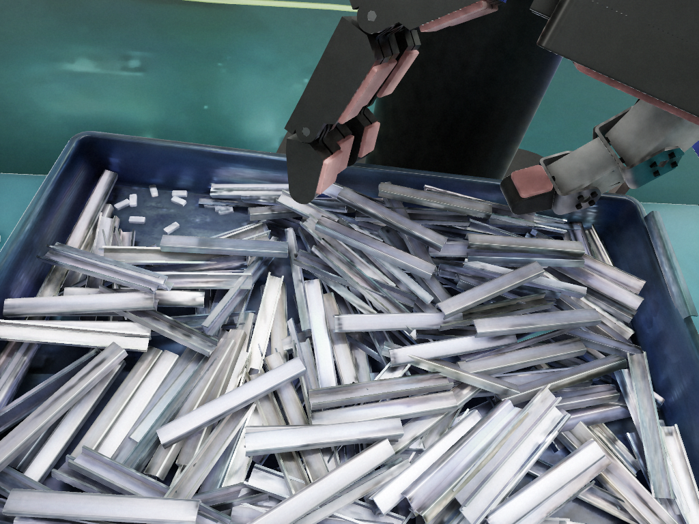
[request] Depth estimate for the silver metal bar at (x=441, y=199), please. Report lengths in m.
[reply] The silver metal bar at (x=441, y=199) sits about 0.328 metres away.
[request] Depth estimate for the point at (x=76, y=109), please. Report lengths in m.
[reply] The point at (x=76, y=109) sits about 1.478 metres away.
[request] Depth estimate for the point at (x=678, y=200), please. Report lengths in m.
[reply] The point at (x=678, y=200) sits about 1.520 metres away.
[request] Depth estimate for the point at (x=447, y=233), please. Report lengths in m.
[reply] The point at (x=447, y=233) sits about 0.351 metres away.
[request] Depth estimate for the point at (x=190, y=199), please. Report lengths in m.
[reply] The point at (x=190, y=199) sits about 0.367 metres away.
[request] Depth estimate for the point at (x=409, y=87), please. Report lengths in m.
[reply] The point at (x=409, y=87) sits about 0.447 metres away.
